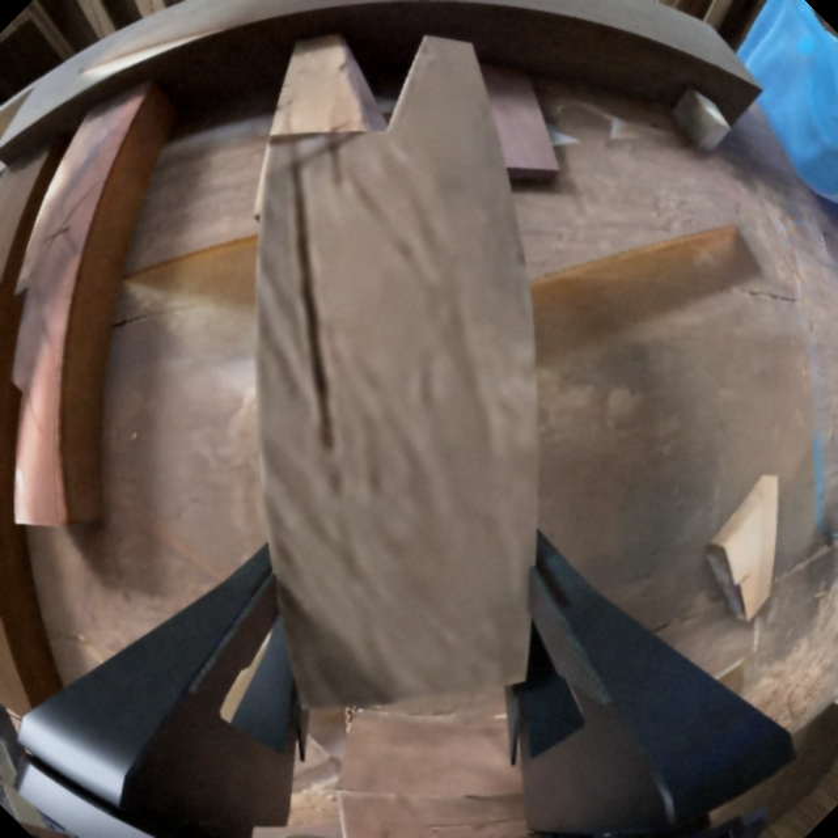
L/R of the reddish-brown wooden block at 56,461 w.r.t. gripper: left
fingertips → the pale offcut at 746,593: 21 centimeters
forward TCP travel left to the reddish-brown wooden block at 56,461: 4 centimeters
